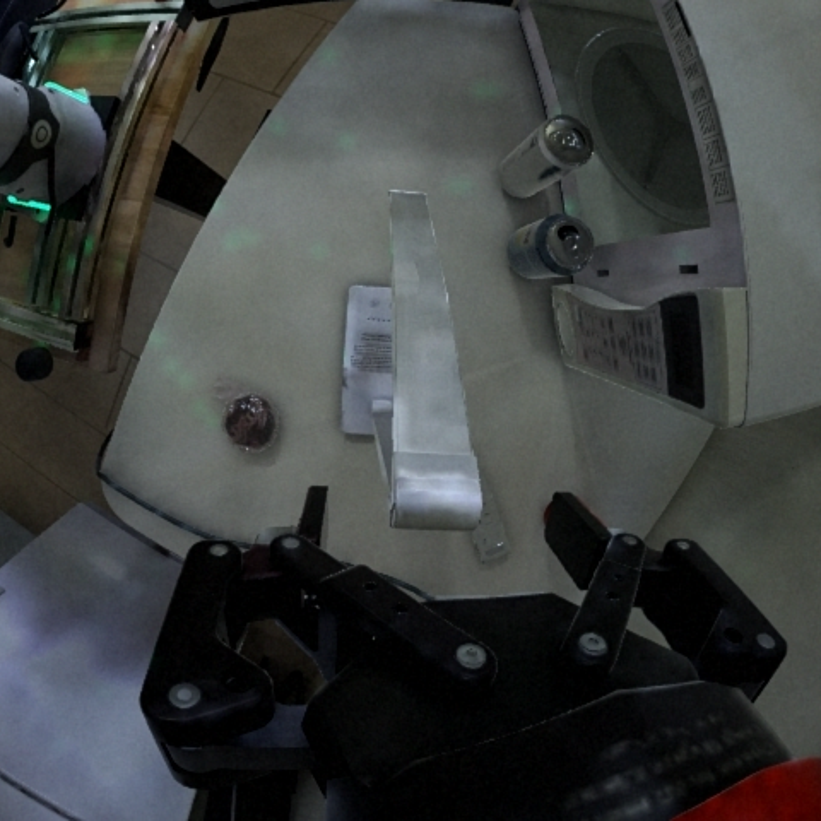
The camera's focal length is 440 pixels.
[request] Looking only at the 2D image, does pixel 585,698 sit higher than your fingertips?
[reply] No
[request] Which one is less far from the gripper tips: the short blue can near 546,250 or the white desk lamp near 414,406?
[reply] The white desk lamp
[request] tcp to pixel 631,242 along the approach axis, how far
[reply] 22.1cm
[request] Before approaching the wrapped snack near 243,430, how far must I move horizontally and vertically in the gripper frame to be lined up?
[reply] Left: 16.9cm, down: 7.9cm
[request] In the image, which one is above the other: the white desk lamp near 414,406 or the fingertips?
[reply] The white desk lamp near 414,406
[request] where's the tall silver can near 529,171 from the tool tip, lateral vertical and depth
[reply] Right: 14.7cm, up: 21.5cm, forward: 28.5cm
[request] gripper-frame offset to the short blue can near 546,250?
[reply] Right: 15.5cm, up: 12.8cm, forward: 26.1cm
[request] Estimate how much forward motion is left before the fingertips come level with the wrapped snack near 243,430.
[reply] 33.9cm
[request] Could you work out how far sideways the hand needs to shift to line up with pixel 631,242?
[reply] Right: 23.2cm
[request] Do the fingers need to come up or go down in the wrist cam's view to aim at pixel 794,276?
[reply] Up
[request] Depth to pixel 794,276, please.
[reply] 20.9cm
